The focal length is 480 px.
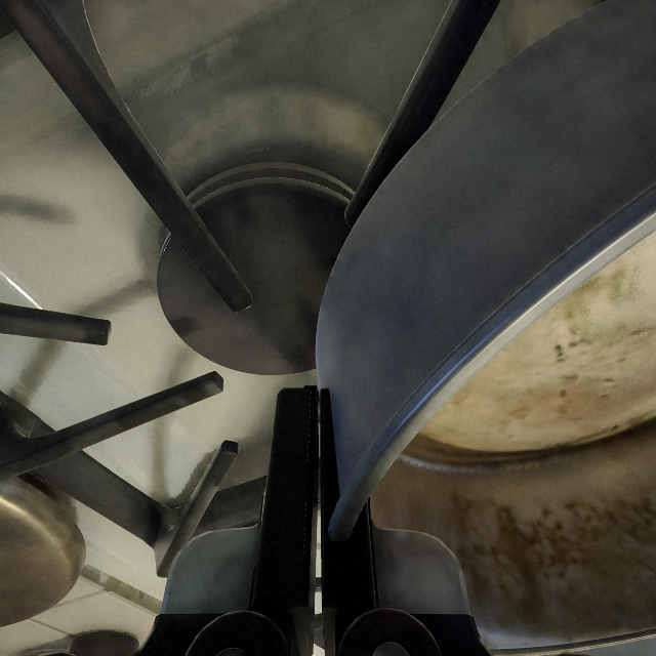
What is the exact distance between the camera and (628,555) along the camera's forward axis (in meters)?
0.143

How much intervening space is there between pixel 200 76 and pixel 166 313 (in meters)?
0.077

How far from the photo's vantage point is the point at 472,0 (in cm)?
8.9

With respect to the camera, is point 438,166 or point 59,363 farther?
point 59,363

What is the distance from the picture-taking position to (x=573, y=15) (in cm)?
13.2

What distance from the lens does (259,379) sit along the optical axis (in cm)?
23.2

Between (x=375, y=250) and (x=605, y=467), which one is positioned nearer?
(x=375, y=250)

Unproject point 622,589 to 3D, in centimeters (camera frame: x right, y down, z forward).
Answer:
(8.5, 7.5, 13.7)

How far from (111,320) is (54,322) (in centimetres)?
7.4

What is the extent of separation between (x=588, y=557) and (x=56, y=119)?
8.22 inches

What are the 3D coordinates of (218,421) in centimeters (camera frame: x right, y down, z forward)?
(-5.7, 4.9, 24.8)

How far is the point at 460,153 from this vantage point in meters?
0.068

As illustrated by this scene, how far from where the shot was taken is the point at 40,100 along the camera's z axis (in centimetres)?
13.4

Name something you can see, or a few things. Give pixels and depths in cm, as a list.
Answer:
- burner grate (135,507): 23.3 cm

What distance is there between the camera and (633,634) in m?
0.129

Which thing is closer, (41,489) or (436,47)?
(436,47)

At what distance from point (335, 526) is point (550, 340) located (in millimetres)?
94

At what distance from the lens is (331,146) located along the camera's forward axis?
15.3cm
